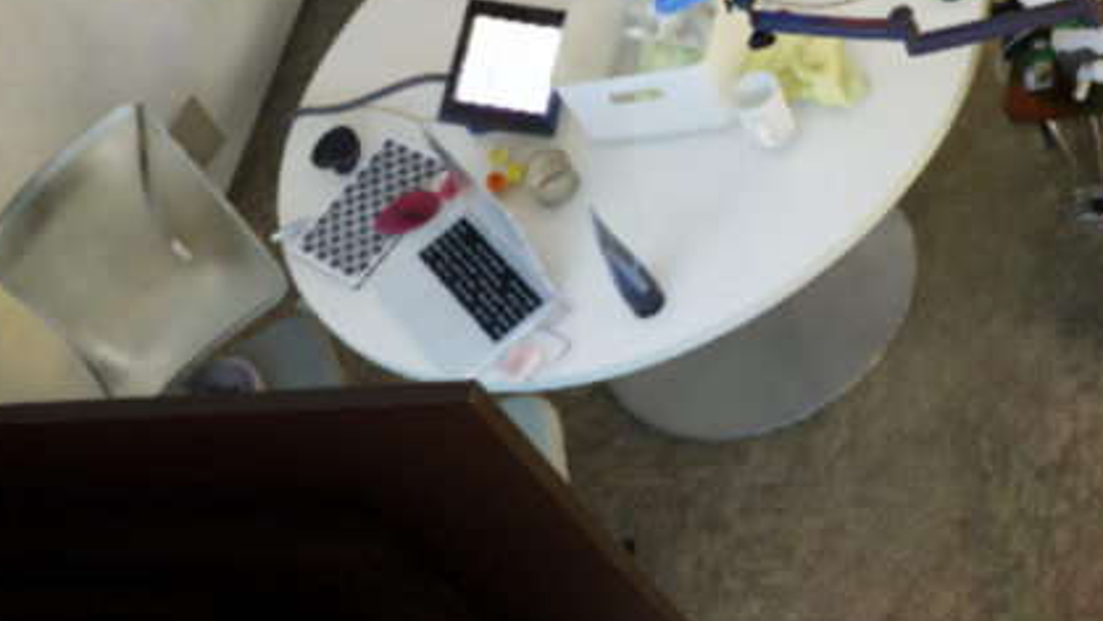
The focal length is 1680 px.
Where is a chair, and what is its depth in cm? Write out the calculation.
Location: (164, 248)
Opposite edges: (47, 163), (207, 357)
Size in pixels = sqrt((207 - 47)^2 + (357 - 163)^2) = 251 px
Physical size ≈ 48.7 cm
Distance = focal length * physical size / size in pixels = 1680 * 48.7 / 251 = 326.0 cm
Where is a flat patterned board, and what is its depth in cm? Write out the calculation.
Location: (356, 206)
Opposite edges: (321, 270), (426, 149)
Size in pixels = sqrt((426 - 321)^2 + (270 - 149)^2) = 160 px
Physical size ≈ 29.2 cm
Distance = focal length * physical size / size in pixels = 1680 * 29.2 / 160 = 306.6 cm
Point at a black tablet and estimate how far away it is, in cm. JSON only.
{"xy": [504, 40], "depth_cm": 305.3}
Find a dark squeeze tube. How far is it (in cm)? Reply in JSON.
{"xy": [633, 274], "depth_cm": 254.1}
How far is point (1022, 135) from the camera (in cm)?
352.1
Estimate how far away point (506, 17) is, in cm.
308.8
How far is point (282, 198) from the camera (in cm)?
314.6
